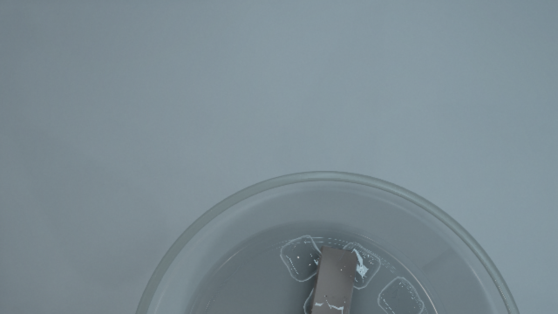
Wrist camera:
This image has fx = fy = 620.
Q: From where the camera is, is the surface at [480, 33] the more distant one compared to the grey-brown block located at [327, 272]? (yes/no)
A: yes
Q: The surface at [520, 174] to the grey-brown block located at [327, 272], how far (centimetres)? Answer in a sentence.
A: I get 11.9 cm.
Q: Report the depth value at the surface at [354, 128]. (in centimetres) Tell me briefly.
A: About 33.9 cm.
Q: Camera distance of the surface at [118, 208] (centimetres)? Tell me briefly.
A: 32.7 cm, roughly.
